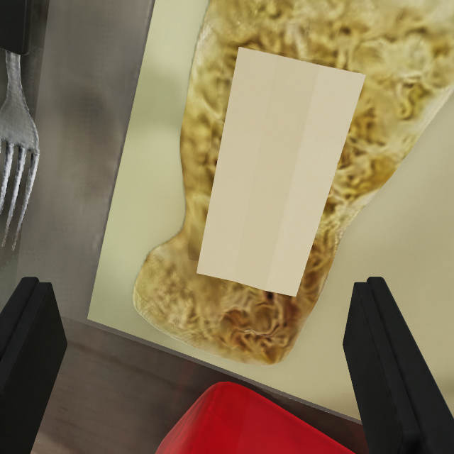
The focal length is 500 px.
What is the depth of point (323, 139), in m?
0.19
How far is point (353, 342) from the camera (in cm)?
12.0
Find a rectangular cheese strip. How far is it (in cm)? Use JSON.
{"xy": [264, 206], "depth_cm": 21.0}
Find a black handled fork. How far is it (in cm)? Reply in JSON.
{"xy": [18, 29], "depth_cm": 20.3}
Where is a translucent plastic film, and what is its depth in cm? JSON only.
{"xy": [81, 58], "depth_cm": 21.3}
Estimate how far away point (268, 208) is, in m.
0.21
